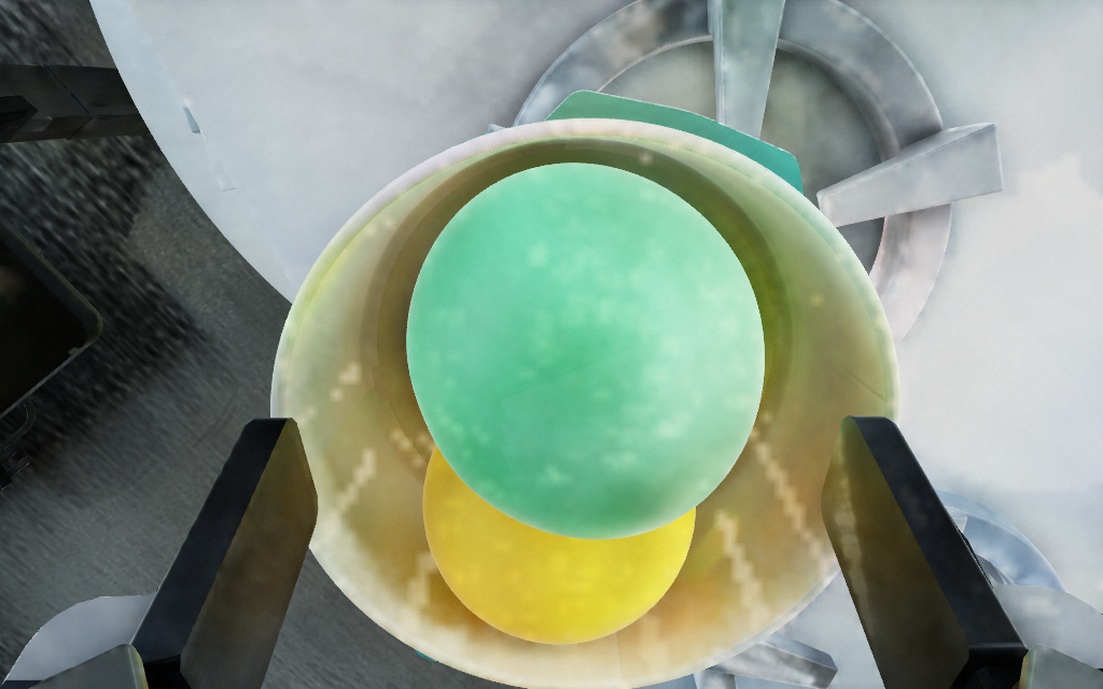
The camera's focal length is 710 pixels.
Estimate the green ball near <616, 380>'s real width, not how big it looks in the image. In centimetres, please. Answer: 5.6cm.
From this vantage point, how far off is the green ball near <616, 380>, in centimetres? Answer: 9.3cm.
